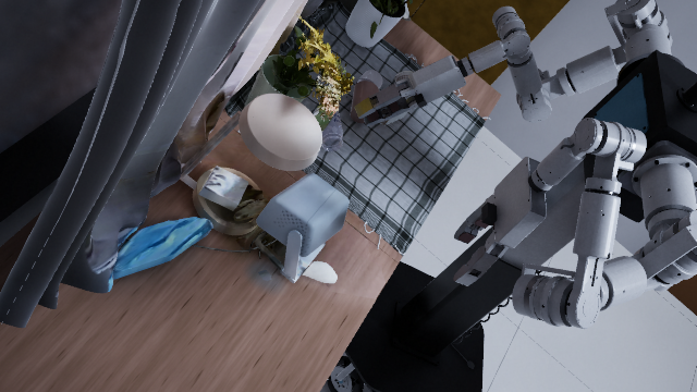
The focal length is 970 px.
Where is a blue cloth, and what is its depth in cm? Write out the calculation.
Pixel: (142, 248)
Endpoints: (153, 224), (166, 262)
Size in the image = √((166 − 153)² + (262 − 224)²) = 40 px
True size ≈ 9.0 cm
Depth = focal length × true size / size in the image = 970 × 9.0 / 40 = 218.2 cm
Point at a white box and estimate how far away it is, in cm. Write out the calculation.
Pixel: (220, 180)
Endpoints: (206, 179), (241, 196)
Size in the image = √((241 − 206)² + (196 − 179)²) = 39 px
True size ≈ 9.2 cm
Depth = focal length × true size / size in the image = 970 × 9.2 / 39 = 228.8 cm
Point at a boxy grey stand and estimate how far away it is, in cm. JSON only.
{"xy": [321, 217], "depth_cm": 223.6}
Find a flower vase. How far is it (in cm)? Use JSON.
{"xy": [286, 77], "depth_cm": 253.1}
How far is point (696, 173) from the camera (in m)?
2.201
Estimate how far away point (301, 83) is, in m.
2.497
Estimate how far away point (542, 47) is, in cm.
409.1
